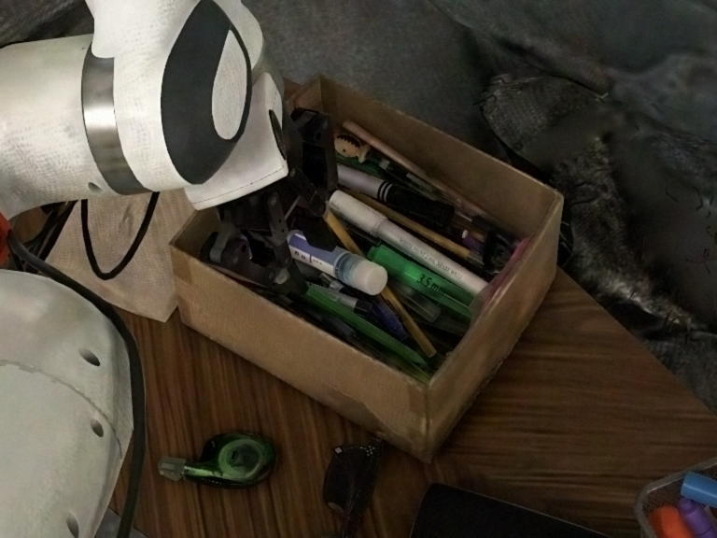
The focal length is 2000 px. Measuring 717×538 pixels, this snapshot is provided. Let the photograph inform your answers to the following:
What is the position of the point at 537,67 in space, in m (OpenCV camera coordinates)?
(0.199, -0.223, 2.220)

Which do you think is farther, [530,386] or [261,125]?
[530,386]

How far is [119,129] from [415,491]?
45.9 cm

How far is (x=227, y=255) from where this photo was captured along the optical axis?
1.322 m

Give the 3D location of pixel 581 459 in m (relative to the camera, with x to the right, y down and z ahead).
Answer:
(0.165, 0.141, 1.480)

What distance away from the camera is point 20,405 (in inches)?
36.32

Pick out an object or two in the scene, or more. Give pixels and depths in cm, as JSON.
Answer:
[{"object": "green pencil", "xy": [389, 341], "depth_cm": 147.4}, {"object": "green highlighter", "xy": [425, 286], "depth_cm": 151.2}, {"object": "white marker", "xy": [407, 241], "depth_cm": 152.5}, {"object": "green correction tape dispenser", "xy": [242, 472], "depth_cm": 147.0}]

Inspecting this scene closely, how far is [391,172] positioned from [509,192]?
0.100 metres

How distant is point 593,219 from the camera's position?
2.088m

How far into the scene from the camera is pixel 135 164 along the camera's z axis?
3.704 ft

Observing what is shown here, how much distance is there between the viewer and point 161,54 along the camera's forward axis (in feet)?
3.683

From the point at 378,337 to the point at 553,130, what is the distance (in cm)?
72.9

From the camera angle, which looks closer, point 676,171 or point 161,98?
point 161,98

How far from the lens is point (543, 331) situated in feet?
5.063

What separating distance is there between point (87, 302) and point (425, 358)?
561 millimetres

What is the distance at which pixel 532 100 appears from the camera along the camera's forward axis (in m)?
2.170

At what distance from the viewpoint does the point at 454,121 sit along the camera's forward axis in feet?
7.200

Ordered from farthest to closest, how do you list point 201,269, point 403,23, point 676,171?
point 403,23
point 676,171
point 201,269
